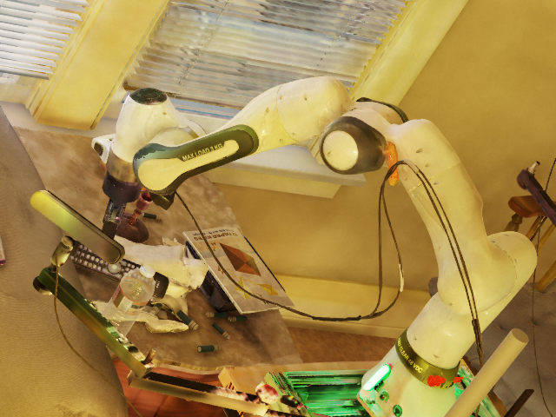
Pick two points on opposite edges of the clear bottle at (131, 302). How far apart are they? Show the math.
Actual span ~ 6.1 cm
Edges: (115, 291), (142, 309)
Span in pixels = sqrt((142 - 115)**2 + (309 - 291)**2) = 32 px
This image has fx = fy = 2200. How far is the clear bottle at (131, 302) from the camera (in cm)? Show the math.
Depth = focal length * actual span / span in pixels = 2200 * 6.1 / 32 = 419.4 cm
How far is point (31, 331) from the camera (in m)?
3.935
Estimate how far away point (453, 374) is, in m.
3.980
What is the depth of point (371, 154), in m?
3.862
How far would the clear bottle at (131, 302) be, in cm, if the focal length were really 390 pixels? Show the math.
Depth = focal length * actual span / span in pixels = 390 * 6.1 / 32 = 74.3 cm
